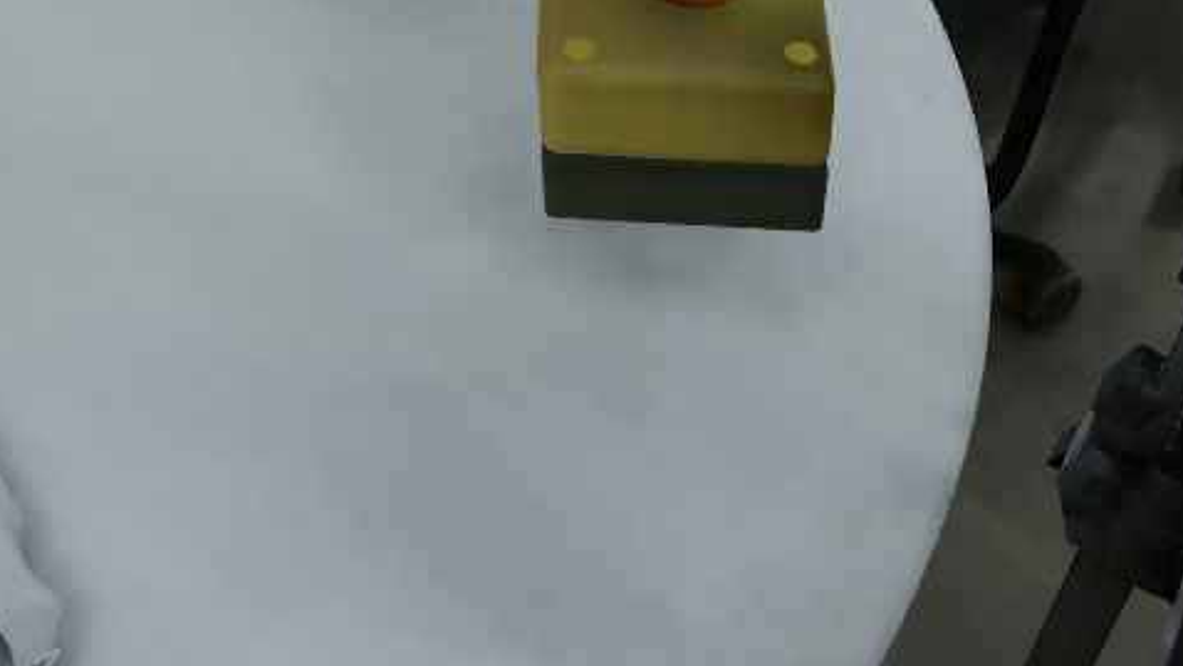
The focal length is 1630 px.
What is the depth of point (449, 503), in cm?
48.2
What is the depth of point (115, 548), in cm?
46.5
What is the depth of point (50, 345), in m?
0.519
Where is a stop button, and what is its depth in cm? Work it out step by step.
Position in the image: (689, 55)
Edge pixels: (537, 21), (828, 31)
Size in pixels = sqrt((828 - 537)^2 + (31 - 21)^2) = 291 px
True size ≈ 7.3 cm
Distance = focal length * true size / size in pixels = 1630 * 7.3 / 291 = 40.9 cm
